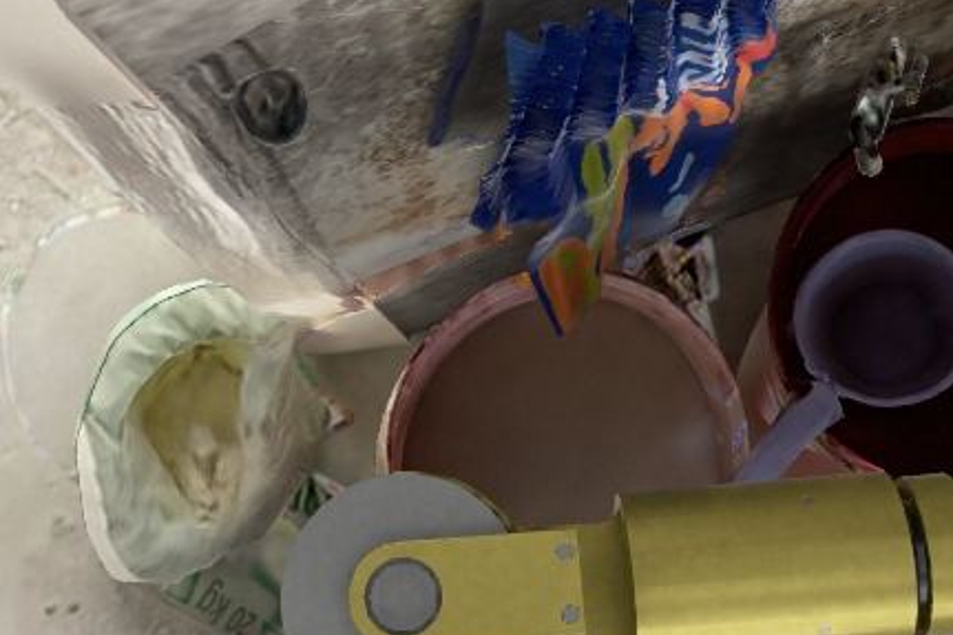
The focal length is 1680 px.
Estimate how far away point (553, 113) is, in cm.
91.5
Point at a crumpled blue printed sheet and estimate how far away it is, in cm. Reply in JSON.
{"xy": [613, 107], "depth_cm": 95.5}
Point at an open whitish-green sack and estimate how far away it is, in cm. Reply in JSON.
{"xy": [162, 461], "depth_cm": 160.5}
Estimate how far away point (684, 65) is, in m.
1.008
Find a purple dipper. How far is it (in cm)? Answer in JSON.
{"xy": [872, 293], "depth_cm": 142.0}
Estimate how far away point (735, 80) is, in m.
1.120
